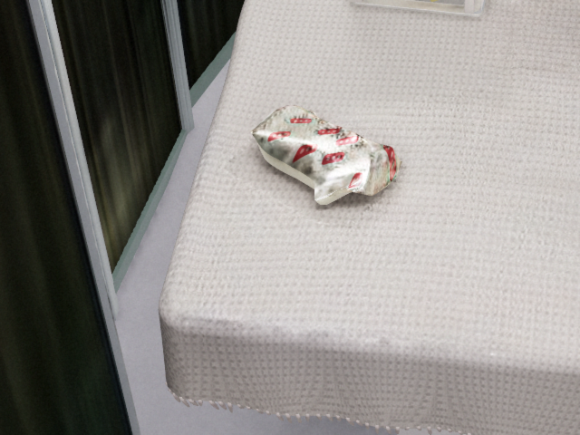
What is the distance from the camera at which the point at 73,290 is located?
55.02 inches

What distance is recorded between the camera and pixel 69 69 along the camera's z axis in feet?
6.64

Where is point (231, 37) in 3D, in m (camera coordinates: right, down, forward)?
(-0.111, -0.340, 2.711)

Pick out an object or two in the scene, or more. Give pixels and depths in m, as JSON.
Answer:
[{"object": "silver snack pack", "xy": [311, 143], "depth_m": 1.473}]

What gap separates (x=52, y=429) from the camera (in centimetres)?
141.0

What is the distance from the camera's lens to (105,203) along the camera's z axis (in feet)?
7.38

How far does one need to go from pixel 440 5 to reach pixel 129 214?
85.9 centimetres

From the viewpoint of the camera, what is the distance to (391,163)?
1.48 metres

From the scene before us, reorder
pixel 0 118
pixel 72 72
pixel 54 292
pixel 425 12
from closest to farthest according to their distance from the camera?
1. pixel 0 118
2. pixel 54 292
3. pixel 425 12
4. pixel 72 72

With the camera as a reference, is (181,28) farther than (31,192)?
Yes

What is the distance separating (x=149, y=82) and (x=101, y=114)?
241 mm

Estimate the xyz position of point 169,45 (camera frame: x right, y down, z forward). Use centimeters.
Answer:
(-21.0, -29.8, 248.9)

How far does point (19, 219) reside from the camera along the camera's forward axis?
1.25 m

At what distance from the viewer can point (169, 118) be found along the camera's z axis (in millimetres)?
2546

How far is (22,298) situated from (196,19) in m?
1.33

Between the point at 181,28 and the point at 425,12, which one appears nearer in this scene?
the point at 425,12

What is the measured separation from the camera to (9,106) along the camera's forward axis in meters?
1.20

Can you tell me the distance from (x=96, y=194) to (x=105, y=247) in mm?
97
